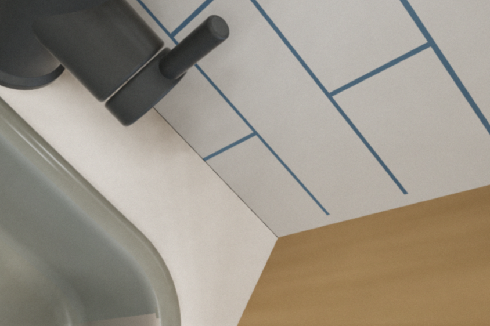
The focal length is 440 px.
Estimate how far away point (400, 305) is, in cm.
13.5
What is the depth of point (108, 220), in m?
0.157
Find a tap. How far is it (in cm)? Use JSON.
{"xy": [139, 87], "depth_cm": 13.1}
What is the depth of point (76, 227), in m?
0.161
